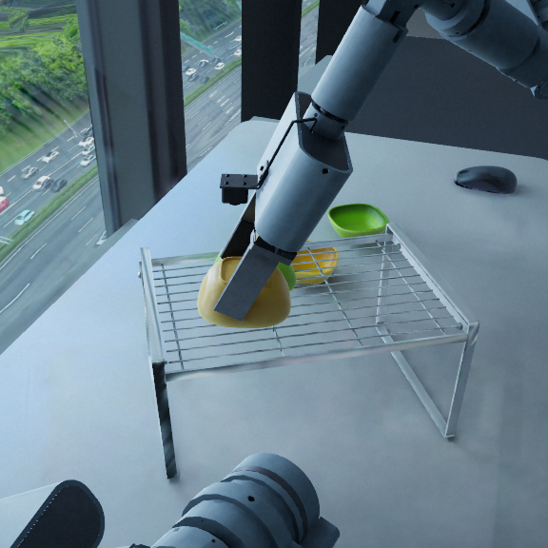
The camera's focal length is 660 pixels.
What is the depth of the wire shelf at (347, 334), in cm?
67.2
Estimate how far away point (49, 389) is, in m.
0.848
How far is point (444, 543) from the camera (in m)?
0.653
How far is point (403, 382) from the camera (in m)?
0.842
